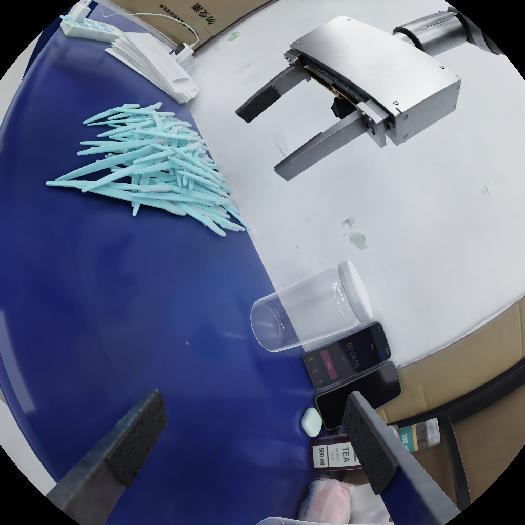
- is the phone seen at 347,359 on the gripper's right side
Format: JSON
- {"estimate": true}
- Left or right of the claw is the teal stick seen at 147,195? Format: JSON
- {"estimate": "left"}
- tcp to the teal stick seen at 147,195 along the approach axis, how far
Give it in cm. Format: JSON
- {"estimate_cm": 12.7}
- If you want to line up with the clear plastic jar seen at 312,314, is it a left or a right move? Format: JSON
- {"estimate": "right"}
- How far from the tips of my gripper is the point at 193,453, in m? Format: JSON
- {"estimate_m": 0.118}
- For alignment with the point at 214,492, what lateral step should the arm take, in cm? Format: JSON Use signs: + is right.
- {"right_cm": -4.1}
